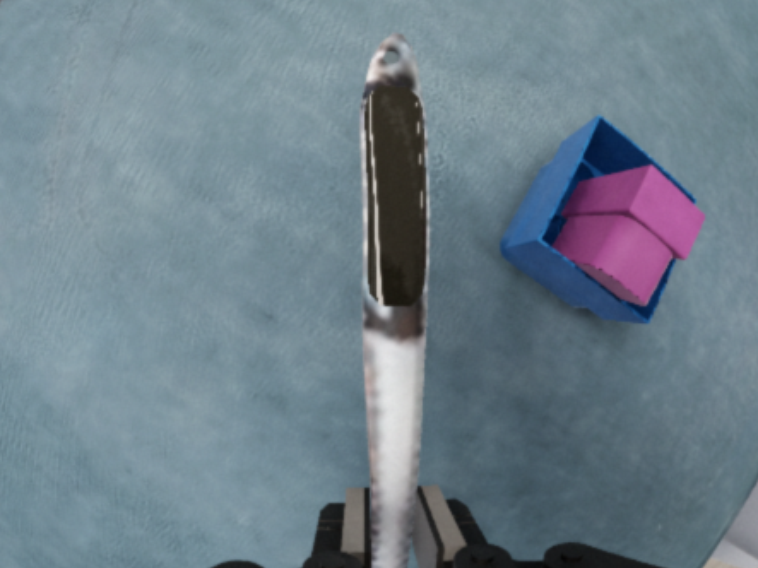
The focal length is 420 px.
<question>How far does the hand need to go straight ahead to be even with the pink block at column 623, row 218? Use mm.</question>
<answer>around 9 mm</answer>
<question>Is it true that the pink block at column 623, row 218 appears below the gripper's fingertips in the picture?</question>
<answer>no</answer>
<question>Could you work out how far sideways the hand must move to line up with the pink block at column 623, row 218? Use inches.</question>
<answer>right 3.1 in</answer>
